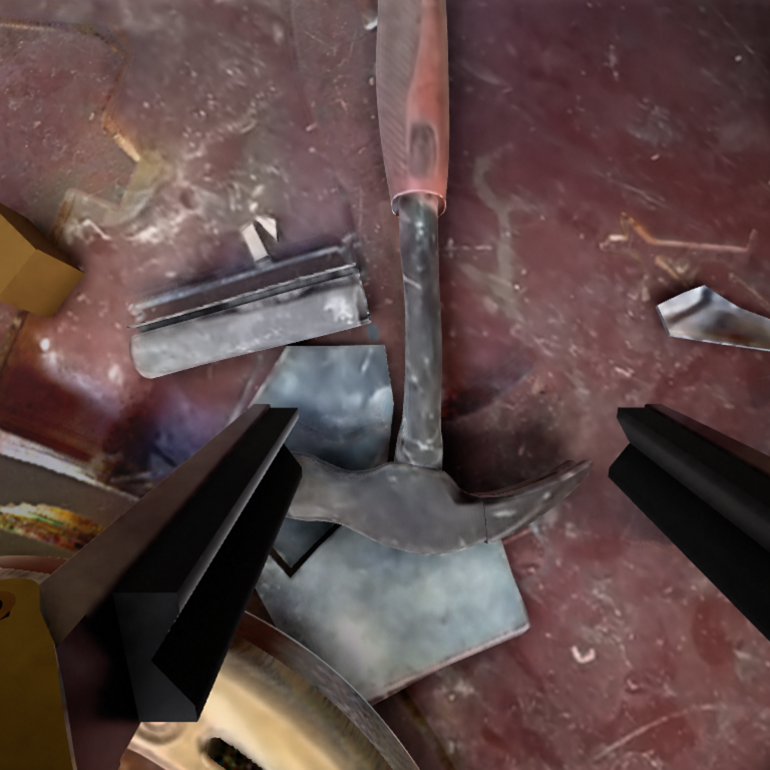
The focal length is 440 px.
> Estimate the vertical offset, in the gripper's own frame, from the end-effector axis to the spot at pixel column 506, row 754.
down by 15.2 cm
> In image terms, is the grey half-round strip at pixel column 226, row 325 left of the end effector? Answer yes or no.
yes
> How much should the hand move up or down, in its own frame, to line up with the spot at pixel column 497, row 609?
down by 9.7 cm
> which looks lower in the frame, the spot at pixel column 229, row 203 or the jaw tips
the jaw tips
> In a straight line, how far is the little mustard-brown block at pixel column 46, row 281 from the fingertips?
22.1 cm
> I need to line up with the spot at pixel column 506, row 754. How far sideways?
right by 3.0 cm
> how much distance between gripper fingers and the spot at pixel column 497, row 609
10.6 cm
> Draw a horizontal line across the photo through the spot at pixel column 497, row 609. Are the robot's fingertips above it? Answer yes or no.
yes
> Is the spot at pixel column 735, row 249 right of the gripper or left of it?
right
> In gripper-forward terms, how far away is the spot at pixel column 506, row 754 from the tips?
1.1 cm
